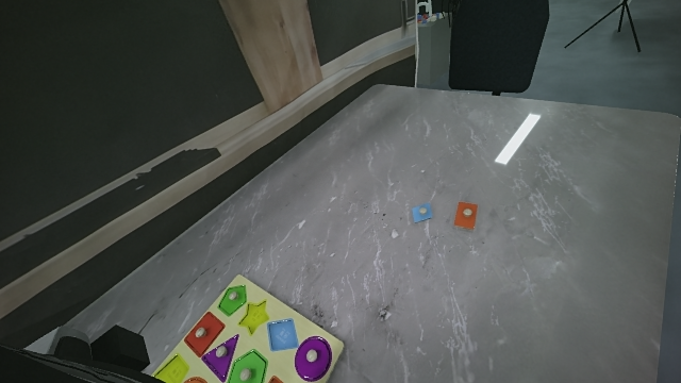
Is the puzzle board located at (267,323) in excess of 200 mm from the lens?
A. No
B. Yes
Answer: B
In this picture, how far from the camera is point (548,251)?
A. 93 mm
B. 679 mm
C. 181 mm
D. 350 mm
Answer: D
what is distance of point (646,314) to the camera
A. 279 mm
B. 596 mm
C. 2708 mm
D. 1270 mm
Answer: A
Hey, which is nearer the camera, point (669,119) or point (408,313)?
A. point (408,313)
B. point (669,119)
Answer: A
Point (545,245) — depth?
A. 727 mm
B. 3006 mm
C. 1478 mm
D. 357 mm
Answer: D
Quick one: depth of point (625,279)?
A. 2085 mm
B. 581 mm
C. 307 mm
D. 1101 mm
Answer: C
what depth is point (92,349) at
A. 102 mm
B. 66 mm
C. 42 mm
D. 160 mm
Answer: D
